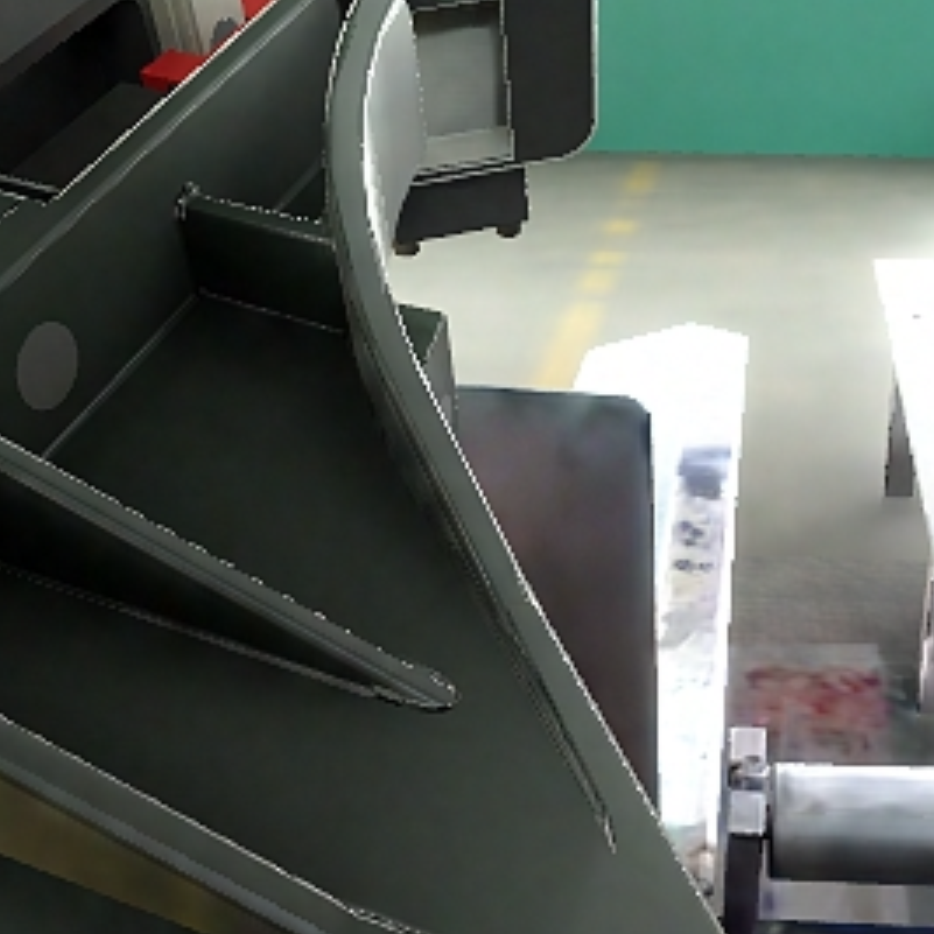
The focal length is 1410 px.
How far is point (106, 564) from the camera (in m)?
0.115
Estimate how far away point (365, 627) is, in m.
0.119
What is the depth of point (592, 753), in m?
0.111
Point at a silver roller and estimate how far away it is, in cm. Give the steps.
Location: (893, 816)
Endpoints: (900, 884), (904, 770)
Size in pixels = sqrt((904 - 900)^2 + (884 - 770)^2) = 114 px
Real size: about 5.0 cm
Distance from the camera = focal length * real size / size in pixels = 1410 * 5.0 / 114 = 61.8 cm
